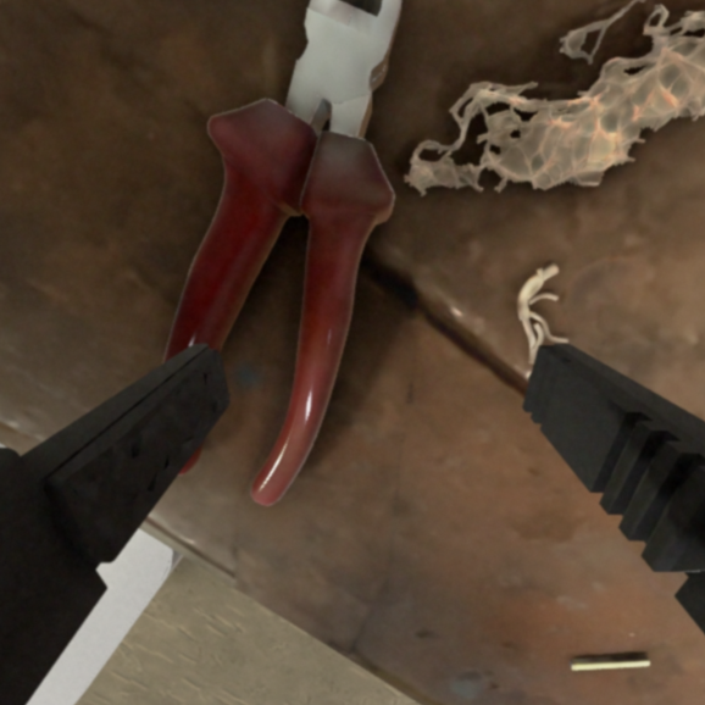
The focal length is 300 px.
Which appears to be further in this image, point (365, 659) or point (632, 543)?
point (365, 659)

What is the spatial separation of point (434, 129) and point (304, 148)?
4.7 cm

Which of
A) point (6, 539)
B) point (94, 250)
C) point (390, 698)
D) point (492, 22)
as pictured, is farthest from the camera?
point (390, 698)

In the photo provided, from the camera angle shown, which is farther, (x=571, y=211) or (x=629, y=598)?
(x=629, y=598)

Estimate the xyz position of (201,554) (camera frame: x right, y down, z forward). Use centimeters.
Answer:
(-6.8, 9.1, 13.5)

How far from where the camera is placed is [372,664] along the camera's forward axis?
142 millimetres

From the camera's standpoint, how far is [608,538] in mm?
121

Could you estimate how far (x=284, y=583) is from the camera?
0.446ft

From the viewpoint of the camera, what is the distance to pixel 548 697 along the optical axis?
0.140 meters

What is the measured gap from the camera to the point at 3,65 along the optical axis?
0.103m

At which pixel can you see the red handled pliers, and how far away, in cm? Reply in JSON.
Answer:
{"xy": [340, 45], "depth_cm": 7.7}

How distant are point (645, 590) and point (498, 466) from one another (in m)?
0.093

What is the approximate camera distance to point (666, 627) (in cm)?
12.8

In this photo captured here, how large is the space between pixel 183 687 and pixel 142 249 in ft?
4.052

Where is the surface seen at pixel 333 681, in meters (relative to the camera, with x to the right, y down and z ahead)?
(-0.049, 0.872, 0.771)

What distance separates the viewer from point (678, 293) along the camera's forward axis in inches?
3.99

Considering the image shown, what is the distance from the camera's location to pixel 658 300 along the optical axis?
10.2cm

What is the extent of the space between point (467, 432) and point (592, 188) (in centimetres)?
9.5
